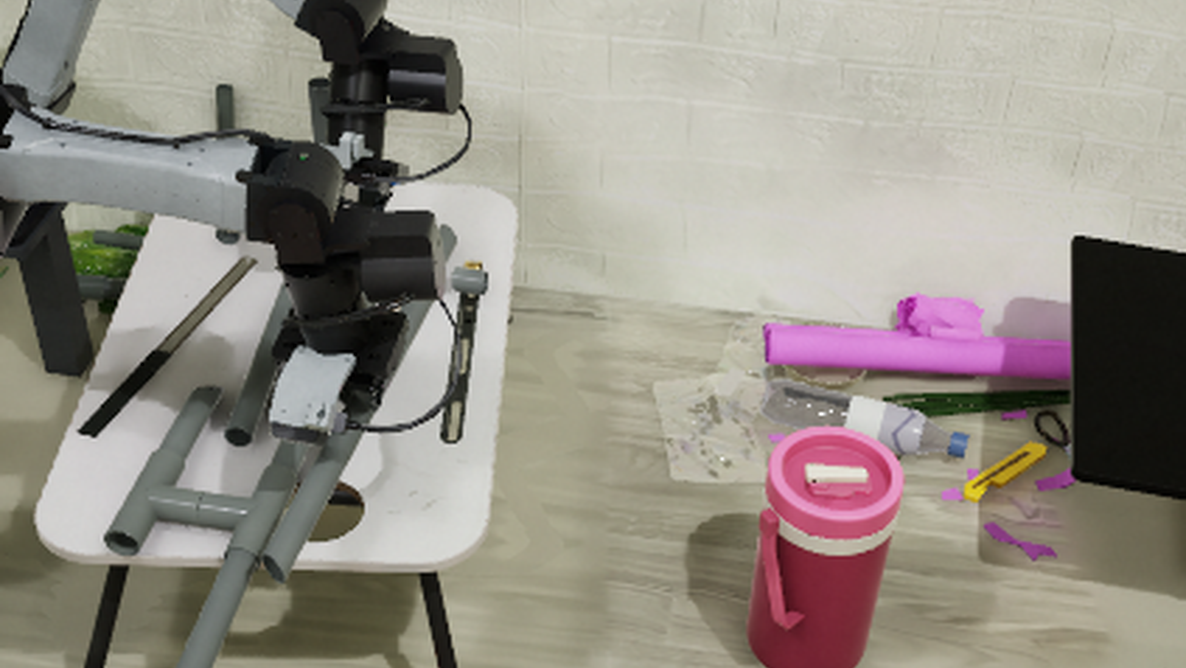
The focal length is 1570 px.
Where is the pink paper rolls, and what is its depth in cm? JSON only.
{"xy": [918, 332], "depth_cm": 199.6}
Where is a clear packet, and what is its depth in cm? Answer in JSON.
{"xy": [705, 416], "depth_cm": 191.8}
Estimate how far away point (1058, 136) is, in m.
1.93
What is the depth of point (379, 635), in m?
1.63
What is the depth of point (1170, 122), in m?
1.90
